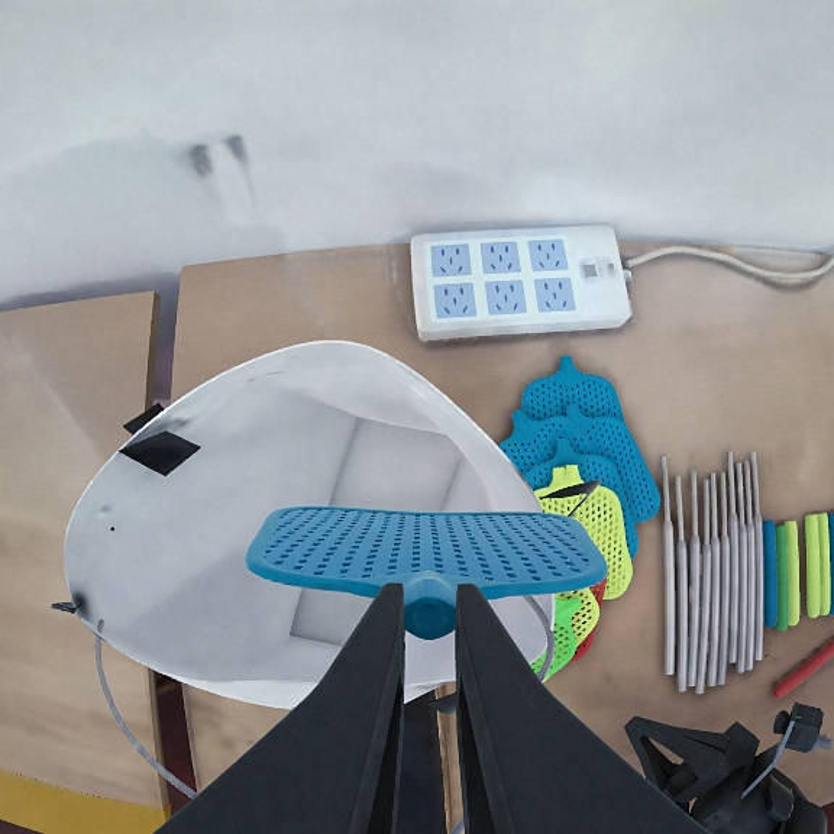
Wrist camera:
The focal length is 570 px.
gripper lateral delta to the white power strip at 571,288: Right 12.6 centimeters
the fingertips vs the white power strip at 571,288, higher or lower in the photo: Lower
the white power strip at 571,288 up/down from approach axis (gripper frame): Down 4.6 centimeters
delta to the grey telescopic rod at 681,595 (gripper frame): Right 22.4 centimeters; down 27.5 centimeters; forward 26.6 centimeters
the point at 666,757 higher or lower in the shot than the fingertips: Lower
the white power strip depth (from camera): 48.4 centimeters
